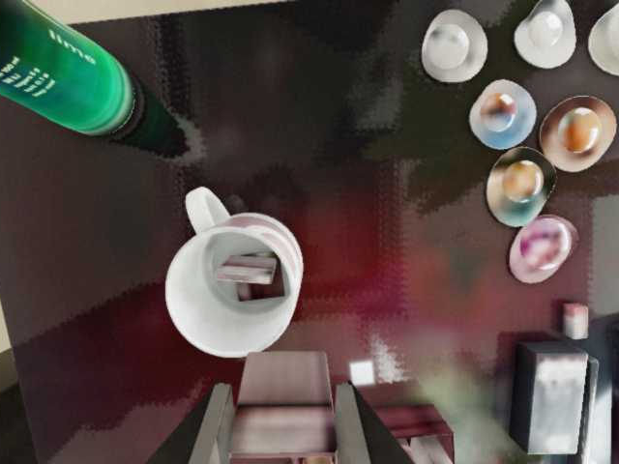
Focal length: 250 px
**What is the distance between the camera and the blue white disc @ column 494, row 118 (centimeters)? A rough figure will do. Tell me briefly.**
25 cm.

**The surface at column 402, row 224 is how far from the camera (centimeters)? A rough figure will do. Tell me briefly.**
Close to 25 cm.

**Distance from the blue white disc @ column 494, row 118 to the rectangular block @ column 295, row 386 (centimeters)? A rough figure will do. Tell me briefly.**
I'd say 28 cm.

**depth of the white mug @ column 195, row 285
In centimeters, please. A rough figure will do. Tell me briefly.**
Depth: 21 cm.

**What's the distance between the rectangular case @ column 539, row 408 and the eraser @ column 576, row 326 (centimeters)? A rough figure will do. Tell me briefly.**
Best guess: 9 cm.

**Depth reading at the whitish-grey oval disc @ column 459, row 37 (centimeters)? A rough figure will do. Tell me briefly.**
It's about 24 cm away.

